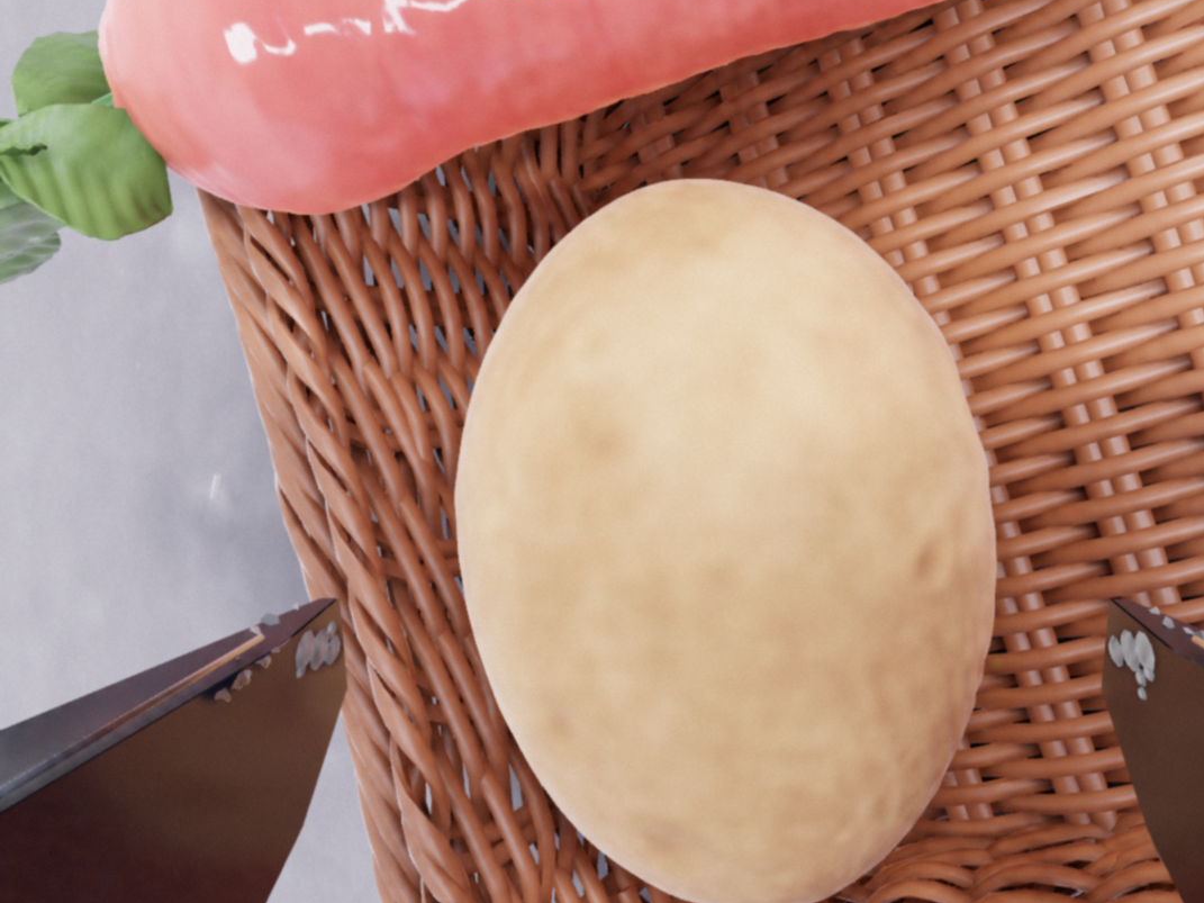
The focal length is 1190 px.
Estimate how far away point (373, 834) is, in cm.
16.6
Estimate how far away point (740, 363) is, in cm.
12.5
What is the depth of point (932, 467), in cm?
13.0
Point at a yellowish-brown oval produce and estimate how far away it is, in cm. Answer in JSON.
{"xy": [640, 470], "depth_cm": 12.5}
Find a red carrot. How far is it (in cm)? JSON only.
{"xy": [329, 75], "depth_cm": 13.6}
